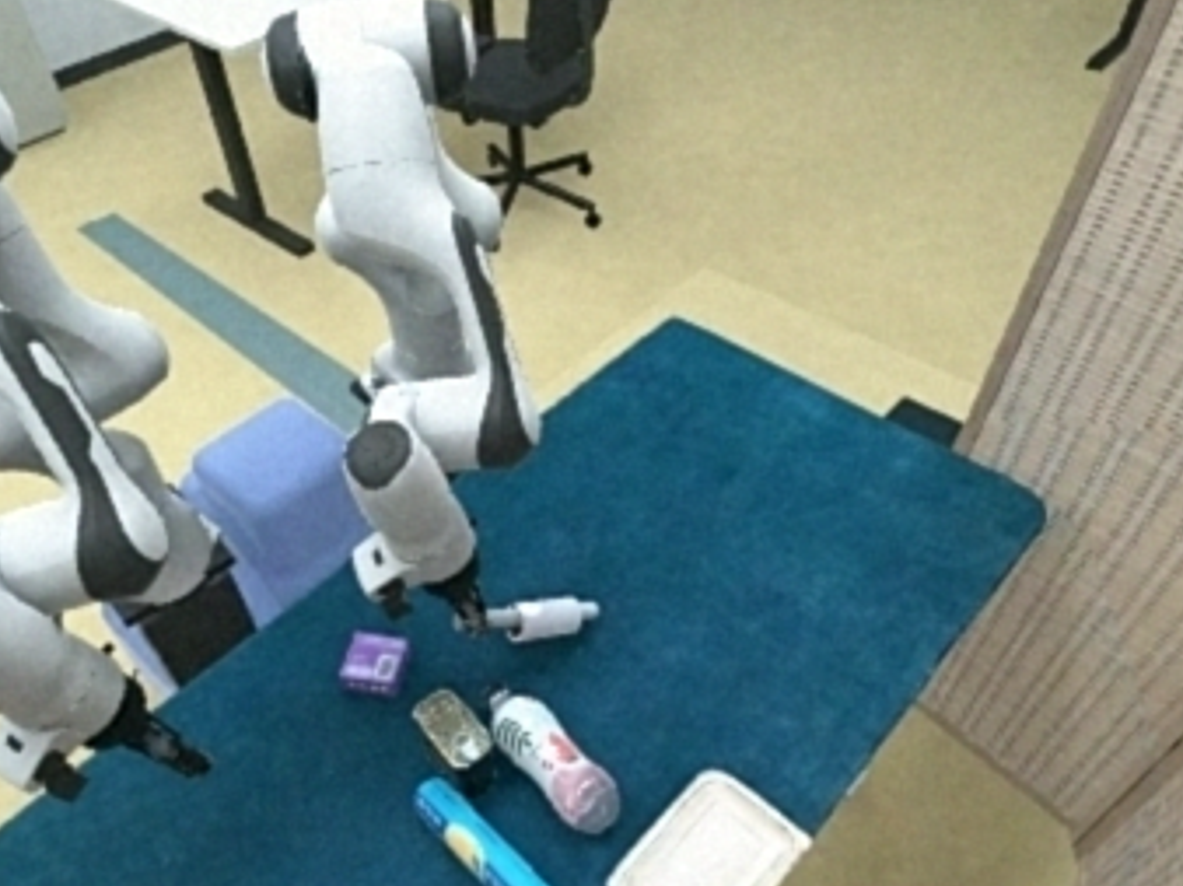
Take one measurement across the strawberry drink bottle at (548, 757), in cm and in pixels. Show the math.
Physical size ≈ 19.8 cm
Edges: (493, 698), (610, 822)
Size in the image = √((610 - 493)² + (822 - 698)²) = 170 px
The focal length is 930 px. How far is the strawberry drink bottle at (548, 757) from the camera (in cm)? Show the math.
Depth = focal length × physical size / size in the image = 930 × 19.8 / 170 = 108.3 cm
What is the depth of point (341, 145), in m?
0.881
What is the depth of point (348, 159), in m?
0.881
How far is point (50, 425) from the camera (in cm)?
76.2
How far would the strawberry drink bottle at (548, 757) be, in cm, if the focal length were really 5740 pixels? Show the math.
Depth = focal length × physical size / size in the image = 5740 × 19.8 / 170 = 668.5 cm
